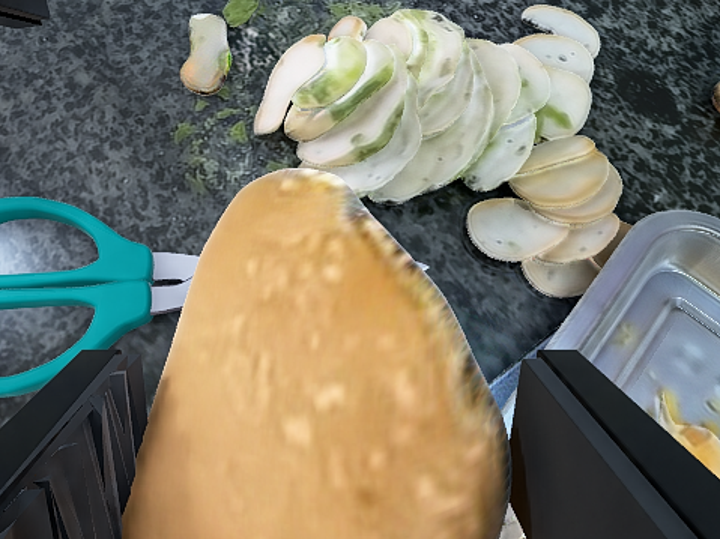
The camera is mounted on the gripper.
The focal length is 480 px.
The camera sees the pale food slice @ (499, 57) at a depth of 26.8 centimetres.
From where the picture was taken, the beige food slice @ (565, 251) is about 24.7 centimetres away.
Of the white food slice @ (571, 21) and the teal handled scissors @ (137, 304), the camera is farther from the white food slice.
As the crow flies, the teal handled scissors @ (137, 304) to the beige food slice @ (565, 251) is 20.5 centimetres.
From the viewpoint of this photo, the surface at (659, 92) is 31.0 centimetres away.
